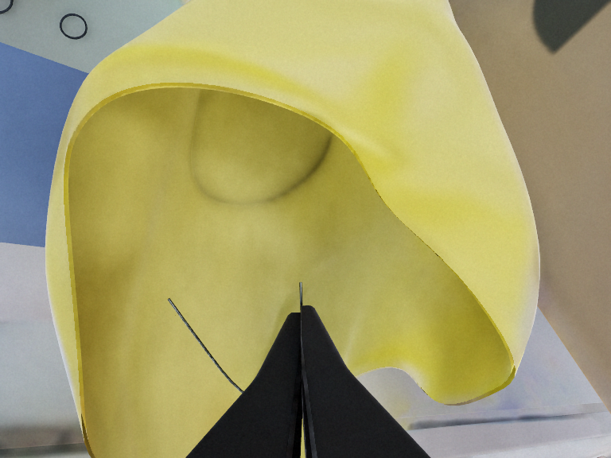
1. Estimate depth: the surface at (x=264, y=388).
about 77 mm
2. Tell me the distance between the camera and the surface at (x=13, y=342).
about 299 mm
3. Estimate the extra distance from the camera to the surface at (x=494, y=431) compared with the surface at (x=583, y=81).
about 260 mm
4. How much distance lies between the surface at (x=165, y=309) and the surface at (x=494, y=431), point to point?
about 366 mm
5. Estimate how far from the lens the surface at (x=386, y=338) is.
about 181 mm
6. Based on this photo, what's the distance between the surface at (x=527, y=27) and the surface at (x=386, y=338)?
about 172 mm
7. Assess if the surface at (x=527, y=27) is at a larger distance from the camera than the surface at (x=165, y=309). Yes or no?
no
